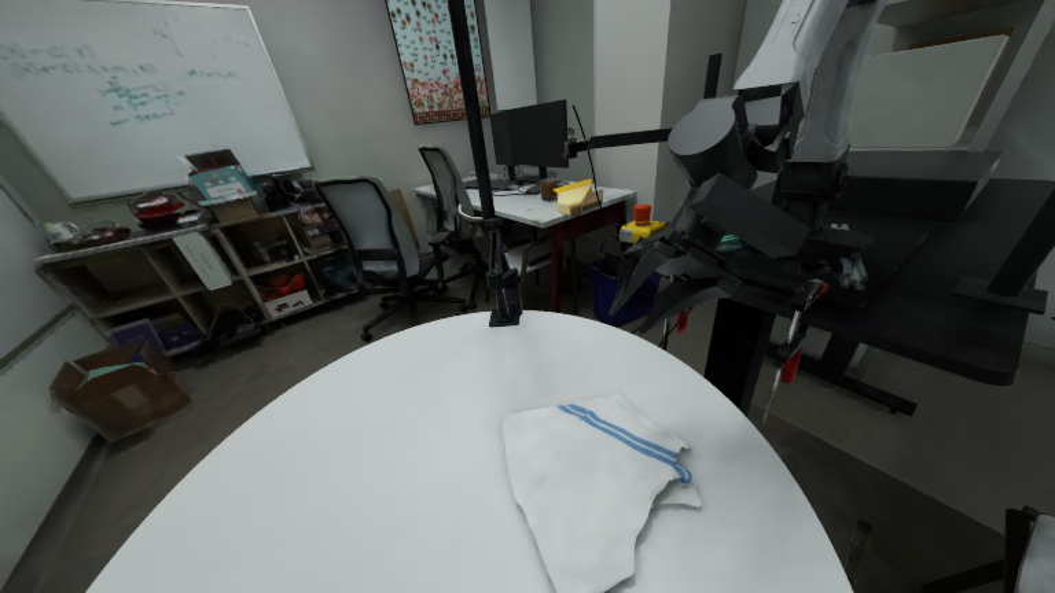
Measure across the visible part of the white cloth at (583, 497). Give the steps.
Real size ≈ 22.0 cm
Endpoints: (523, 509), (692, 476)
Size in pixels = √((692 − 523)² + (509 − 476)²) = 172 px
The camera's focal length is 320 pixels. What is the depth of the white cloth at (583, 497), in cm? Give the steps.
Distance from the camera = focal length × real size / size in pixels = 320 × 22.0 / 172 = 40.9 cm
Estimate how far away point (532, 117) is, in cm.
191.4
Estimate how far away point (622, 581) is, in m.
0.338
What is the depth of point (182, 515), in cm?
44.8
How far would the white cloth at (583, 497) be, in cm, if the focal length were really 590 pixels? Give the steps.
Distance from the camera = focal length × real size / size in pixels = 590 × 22.0 / 172 = 75.5 cm
